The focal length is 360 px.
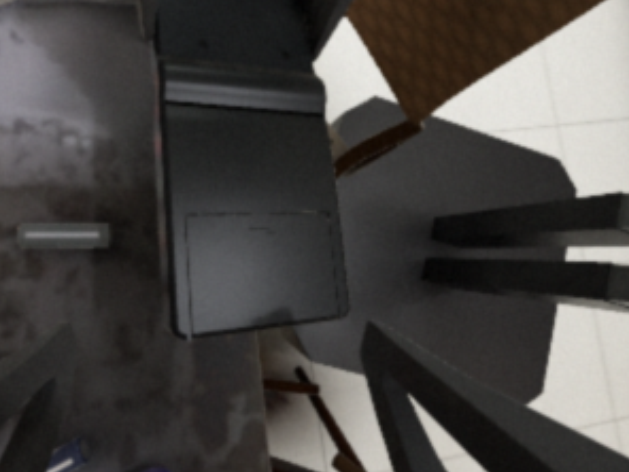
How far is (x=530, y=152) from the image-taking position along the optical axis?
100.5 cm

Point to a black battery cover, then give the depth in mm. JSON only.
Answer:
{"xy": [228, 266], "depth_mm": 131}

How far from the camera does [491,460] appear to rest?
0.236 ft

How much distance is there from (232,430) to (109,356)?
0.086m

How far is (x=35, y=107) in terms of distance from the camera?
179 millimetres

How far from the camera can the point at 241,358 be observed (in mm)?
220

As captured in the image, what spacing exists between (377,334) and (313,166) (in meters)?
0.076

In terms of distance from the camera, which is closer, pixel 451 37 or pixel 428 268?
pixel 451 37

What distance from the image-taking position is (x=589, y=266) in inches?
23.08

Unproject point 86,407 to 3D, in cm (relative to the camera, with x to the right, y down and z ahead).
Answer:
(-13.2, 9.8, 18.6)

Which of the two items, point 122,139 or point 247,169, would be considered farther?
point 122,139

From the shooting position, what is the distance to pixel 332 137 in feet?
1.750

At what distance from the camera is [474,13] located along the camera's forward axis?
42.7 centimetres

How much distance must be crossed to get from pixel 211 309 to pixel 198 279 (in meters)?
0.012

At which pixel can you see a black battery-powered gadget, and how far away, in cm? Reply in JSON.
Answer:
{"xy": [219, 81], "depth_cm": 13.6}

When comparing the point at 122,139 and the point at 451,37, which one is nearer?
the point at 122,139

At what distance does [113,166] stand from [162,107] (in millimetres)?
96

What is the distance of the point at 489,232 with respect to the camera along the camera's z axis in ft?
2.467

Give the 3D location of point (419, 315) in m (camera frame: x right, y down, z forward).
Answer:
(0.207, 0.169, 0.880)
